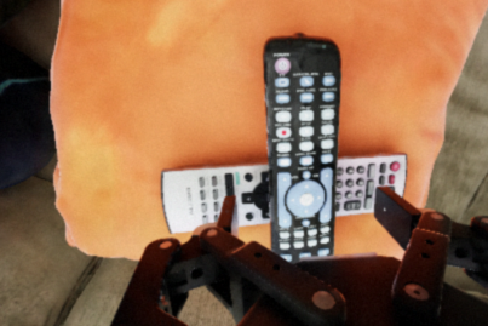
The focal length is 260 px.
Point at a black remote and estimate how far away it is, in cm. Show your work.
Location: (310, 125)
Endpoints: (267, 147), (337, 147)
Apparent span = 337 - 267 = 70 px
Physical span ≈ 4.6 cm
Depth = focal length × physical span / apparent span = 260 × 4.6 / 70 = 17.1 cm
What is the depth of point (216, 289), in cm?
10.9
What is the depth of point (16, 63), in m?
0.30
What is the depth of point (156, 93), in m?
0.18
